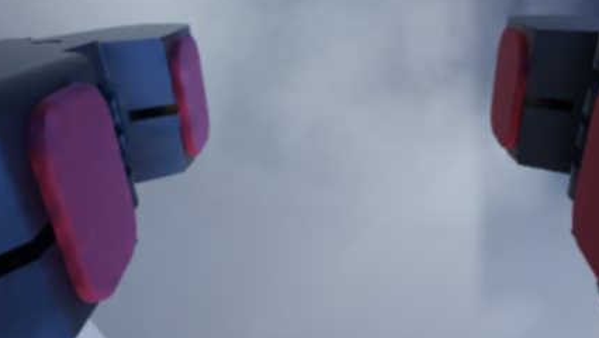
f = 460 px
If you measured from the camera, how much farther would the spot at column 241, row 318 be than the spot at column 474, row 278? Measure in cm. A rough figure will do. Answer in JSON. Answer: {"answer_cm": 23}
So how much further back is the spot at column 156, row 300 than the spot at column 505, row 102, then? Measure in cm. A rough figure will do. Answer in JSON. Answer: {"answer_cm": 119}
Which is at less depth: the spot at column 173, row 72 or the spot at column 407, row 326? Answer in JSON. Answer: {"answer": "spot at column 173, row 72"}
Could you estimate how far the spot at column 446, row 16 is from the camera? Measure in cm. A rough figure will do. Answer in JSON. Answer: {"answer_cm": 78}
